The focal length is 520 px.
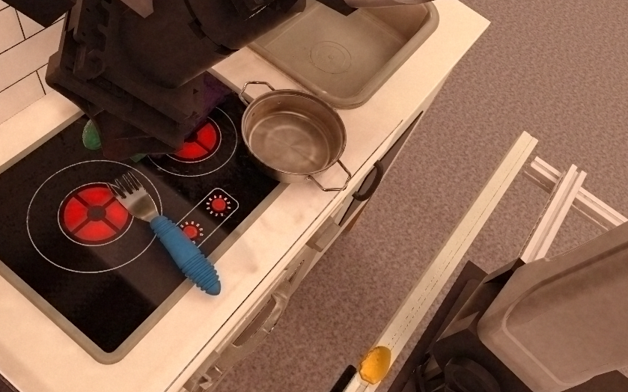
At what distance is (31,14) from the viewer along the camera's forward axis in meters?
0.259

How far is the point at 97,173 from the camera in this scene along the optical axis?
0.465 meters

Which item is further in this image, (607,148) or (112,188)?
(607,148)

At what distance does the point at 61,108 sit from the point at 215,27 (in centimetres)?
26.8

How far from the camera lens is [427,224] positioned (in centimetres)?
128.6

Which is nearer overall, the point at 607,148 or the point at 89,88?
the point at 89,88

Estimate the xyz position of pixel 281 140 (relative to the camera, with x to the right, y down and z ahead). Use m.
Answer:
(-0.033, -0.056, 0.523)

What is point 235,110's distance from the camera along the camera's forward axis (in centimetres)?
53.1

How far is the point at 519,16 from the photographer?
1772mm

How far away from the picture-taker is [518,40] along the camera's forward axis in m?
1.709

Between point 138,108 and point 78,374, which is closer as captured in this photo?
point 138,108

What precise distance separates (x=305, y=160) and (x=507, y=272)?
0.240m

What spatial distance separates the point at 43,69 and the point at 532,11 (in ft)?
5.709

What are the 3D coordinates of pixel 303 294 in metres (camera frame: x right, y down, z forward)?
(-0.023, 0.214, 1.132)

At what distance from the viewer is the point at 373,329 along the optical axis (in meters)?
1.126

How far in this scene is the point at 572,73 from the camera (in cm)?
168.6

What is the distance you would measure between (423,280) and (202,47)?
11.52 inches
